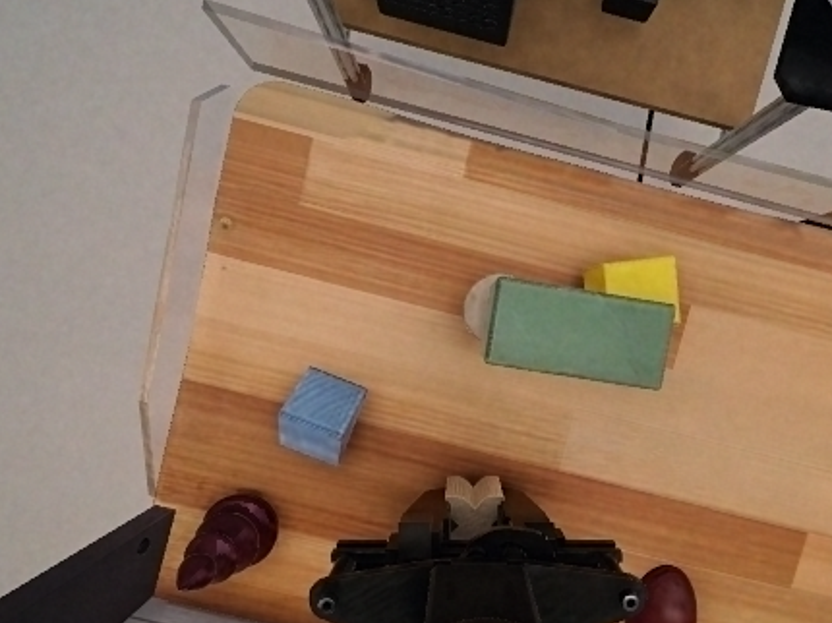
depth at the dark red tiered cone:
19.2 centimeters.
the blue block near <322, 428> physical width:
3.0 centimeters.
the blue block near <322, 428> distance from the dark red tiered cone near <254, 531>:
5.4 centimeters.
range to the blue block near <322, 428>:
19.0 centimeters.
